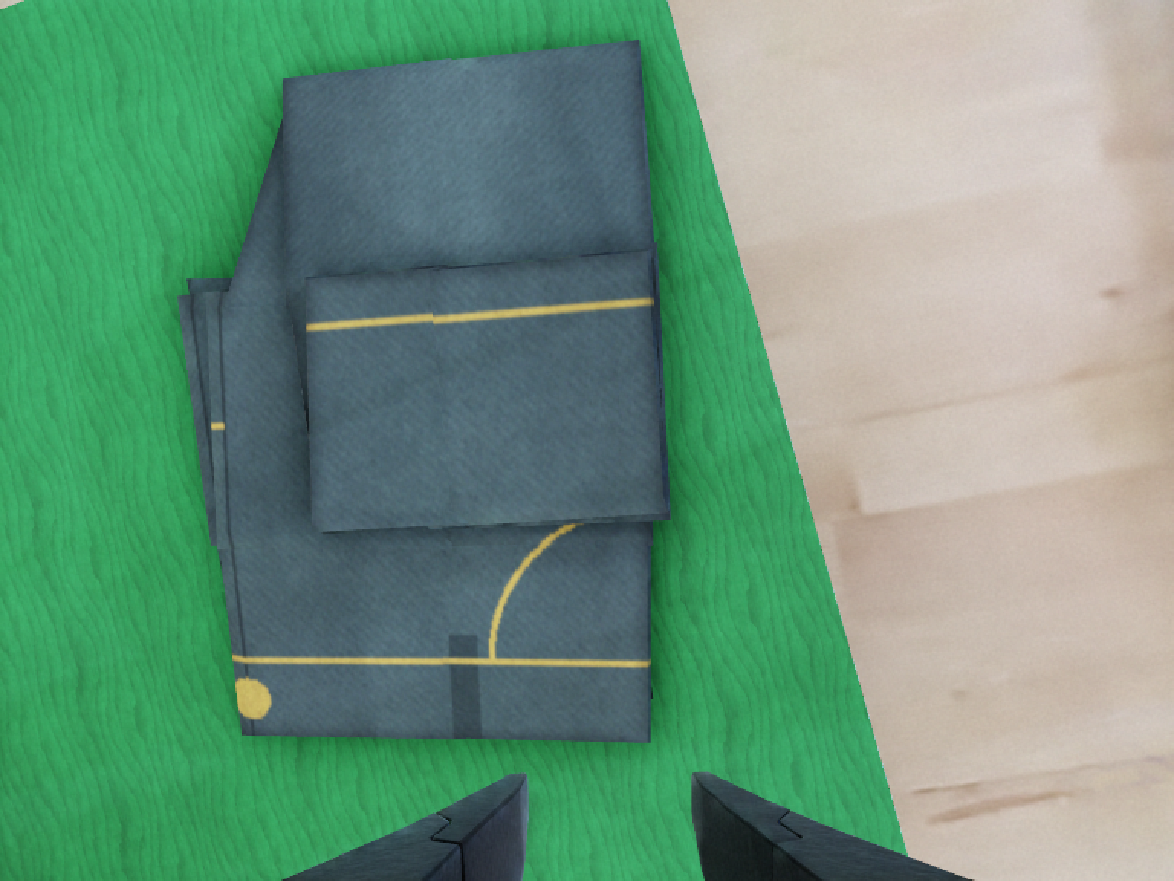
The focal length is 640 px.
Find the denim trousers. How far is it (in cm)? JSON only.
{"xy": [454, 279], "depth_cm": 20.2}
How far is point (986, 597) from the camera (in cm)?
31.4
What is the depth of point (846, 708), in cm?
22.8
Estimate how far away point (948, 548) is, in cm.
31.5
